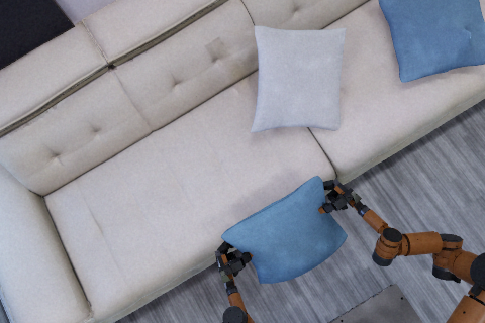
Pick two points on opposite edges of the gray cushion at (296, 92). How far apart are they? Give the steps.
Physical span ≈ 39.5 cm
Opposite edges: (295, 127), (300, 30)
Span in pixels = √((300 − 295)² + (127 − 30)²) = 97 px
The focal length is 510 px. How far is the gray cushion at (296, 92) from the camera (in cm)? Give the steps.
Distance = focal length × physical span / span in pixels = 510 × 39.5 / 97 = 207.7 cm
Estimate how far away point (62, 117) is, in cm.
212.3
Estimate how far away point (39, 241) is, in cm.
218.8
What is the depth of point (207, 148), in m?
2.27
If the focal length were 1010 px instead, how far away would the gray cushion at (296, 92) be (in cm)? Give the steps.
Distance = focal length × physical span / span in pixels = 1010 × 39.5 / 97 = 411.3 cm
